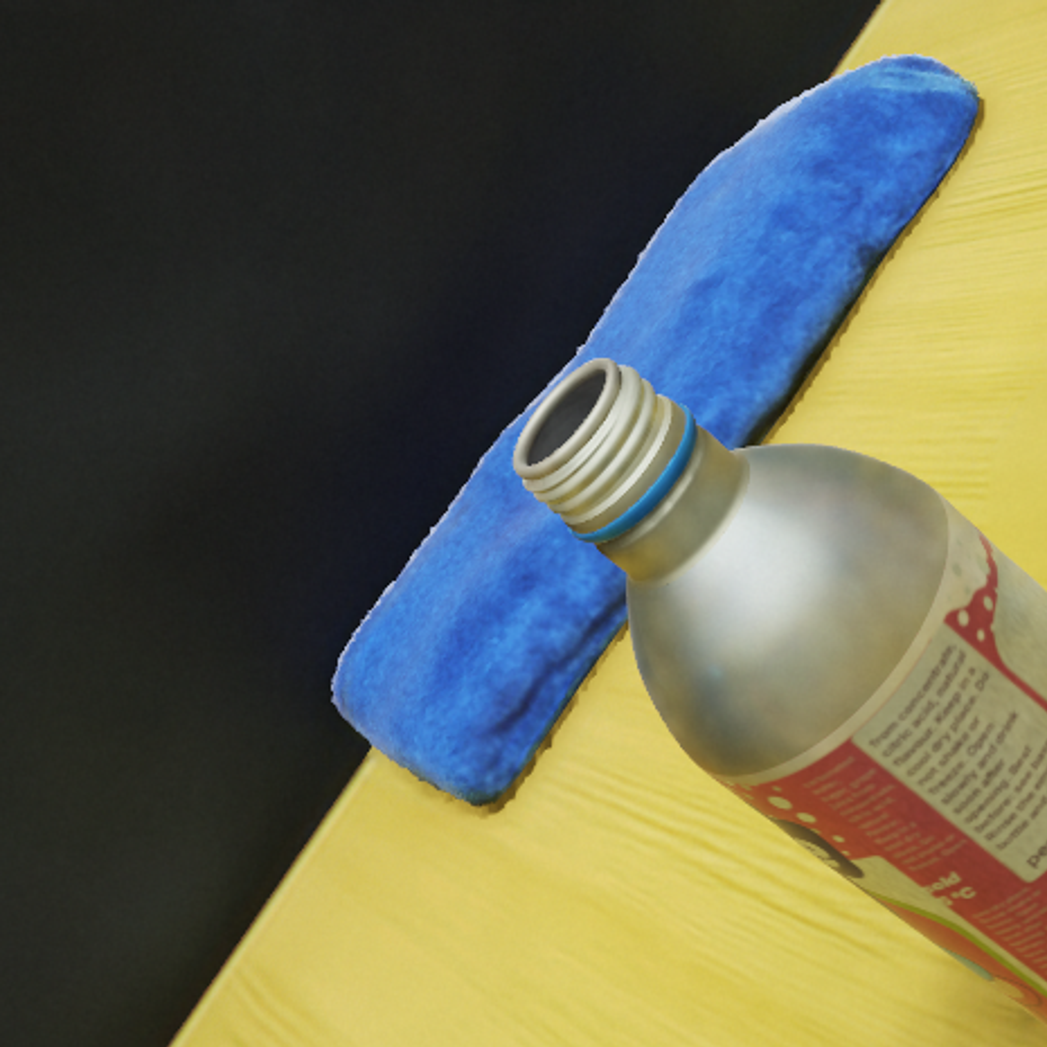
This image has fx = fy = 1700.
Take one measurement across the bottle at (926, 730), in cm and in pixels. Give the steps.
True size ≈ 6.4 cm
Endpoints: (824, 864), (1039, 583)
Apparent size = √((1039 - 824)² + (864 - 583)²) = 354 px
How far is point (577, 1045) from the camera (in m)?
0.523
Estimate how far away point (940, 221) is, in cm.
69.1
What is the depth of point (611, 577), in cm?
66.2
